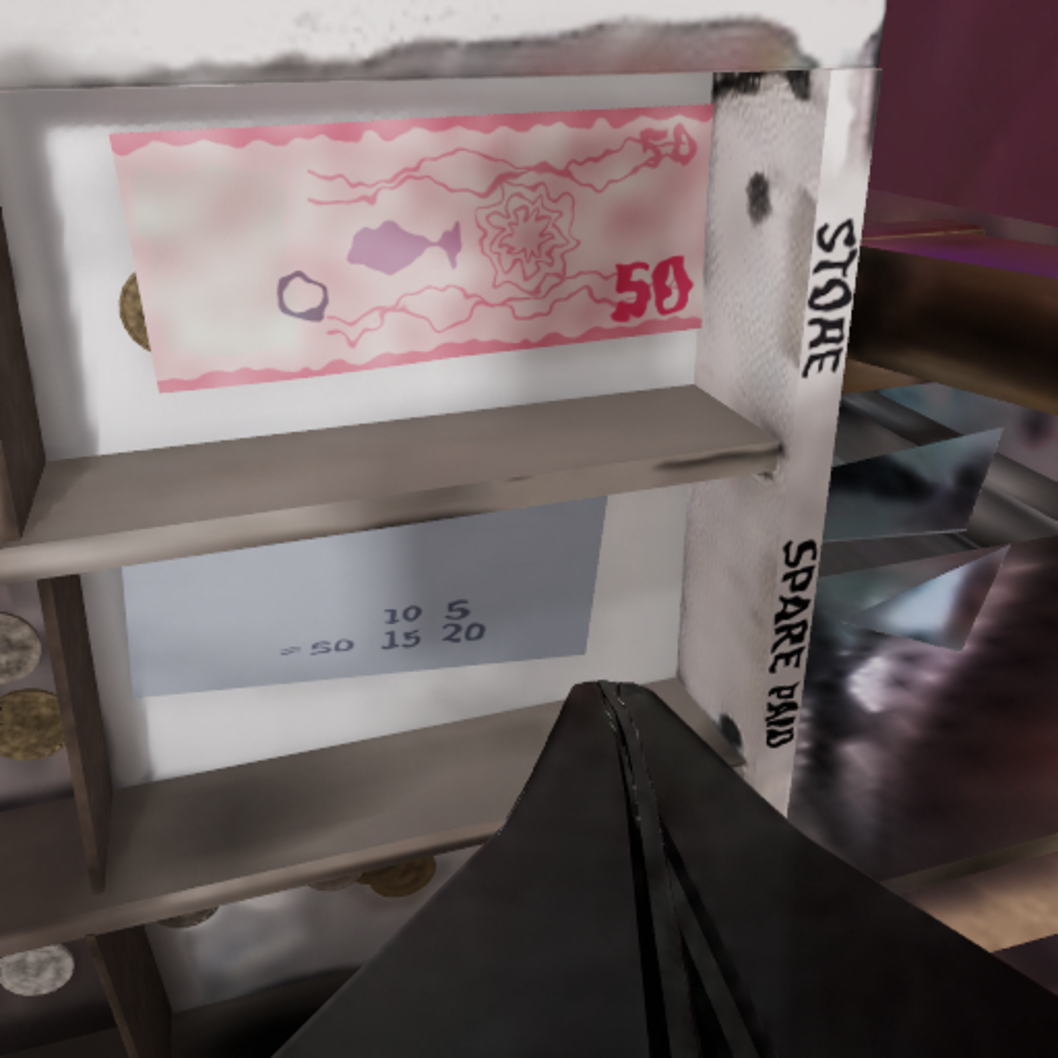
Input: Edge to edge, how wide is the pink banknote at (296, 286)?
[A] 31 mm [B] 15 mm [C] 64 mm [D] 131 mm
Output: C
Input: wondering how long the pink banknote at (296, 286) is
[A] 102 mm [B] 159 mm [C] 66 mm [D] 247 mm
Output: B
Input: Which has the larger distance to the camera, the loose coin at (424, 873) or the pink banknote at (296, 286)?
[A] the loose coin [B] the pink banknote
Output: A
